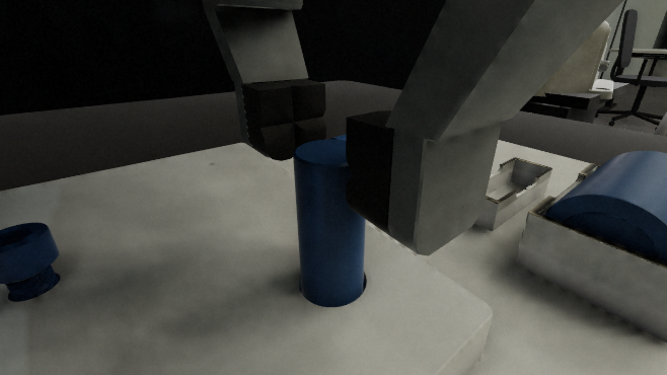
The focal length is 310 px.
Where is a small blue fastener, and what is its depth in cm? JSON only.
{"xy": [14, 261], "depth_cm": 6.7}
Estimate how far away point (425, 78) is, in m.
0.03
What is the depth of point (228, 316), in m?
0.07
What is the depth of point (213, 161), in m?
0.15
